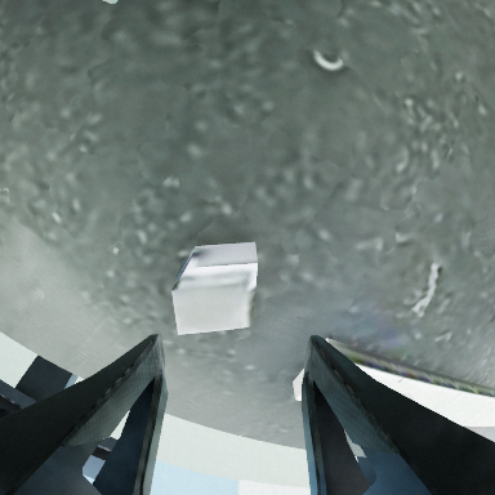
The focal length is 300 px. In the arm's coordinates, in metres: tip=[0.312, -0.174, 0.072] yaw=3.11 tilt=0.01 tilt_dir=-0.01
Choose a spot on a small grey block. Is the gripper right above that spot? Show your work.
Small grey block: at (203, 299)
Spot straight below the gripper: (234, 309)
Error right in the image ≈ -0.012 m
Error up in the image ≈ 0.006 m
Image right, in the arm's axes = (cos(yaw), sin(yaw)) = (cos(3.11), sin(3.11)) = (-1.000, 0.032)
Image up, in the arm's axes = (-sin(yaw), cos(yaw)) = (-0.032, -1.000)
Move = error right × image right + error up × image up = -0.012 × (-1.000, 0.032) + 0.006 × (-0.032, -1.000) = (0.012, -0.006) m
Target = tip + move = (0.312, -0.174) + (0.012, -0.006) = (0.324, -0.180) m
Length of the move = √(0.012² + (-0.006)²) = 0.013 m
Lined up (within 0.02 m)? 0.013 < 0.02, so yes
